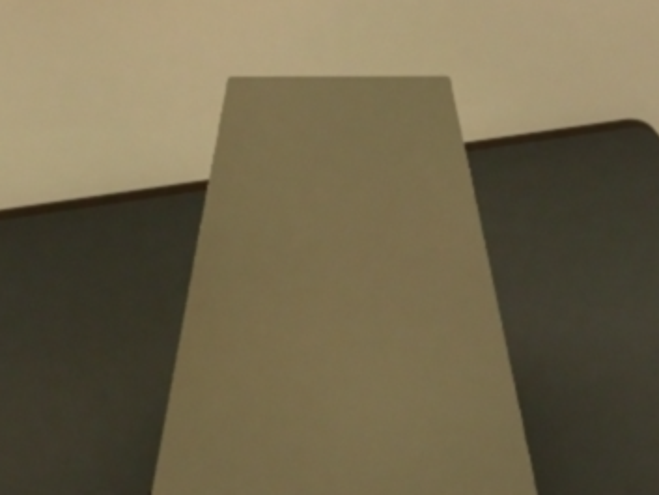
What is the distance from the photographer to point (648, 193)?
0.22 m

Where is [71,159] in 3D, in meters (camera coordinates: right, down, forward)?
(-0.102, -0.035, 0.274)

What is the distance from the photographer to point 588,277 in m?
0.20

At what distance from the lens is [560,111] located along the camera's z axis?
29.1 centimetres

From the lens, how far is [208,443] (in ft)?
0.25

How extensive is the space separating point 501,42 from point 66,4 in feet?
0.73

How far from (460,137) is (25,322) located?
13.8 cm

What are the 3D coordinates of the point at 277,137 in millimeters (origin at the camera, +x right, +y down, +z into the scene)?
(-9, -18, 115)

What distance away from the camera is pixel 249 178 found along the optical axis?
108 millimetres

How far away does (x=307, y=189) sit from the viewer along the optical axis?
0.346ft

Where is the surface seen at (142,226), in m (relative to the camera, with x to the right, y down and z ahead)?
(-0.059, -0.006, 0.216)

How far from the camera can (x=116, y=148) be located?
27.8cm

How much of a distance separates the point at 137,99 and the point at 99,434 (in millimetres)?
175

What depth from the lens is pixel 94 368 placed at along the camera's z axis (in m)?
0.18

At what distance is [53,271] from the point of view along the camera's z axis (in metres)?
0.20

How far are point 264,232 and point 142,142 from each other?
0.20 meters
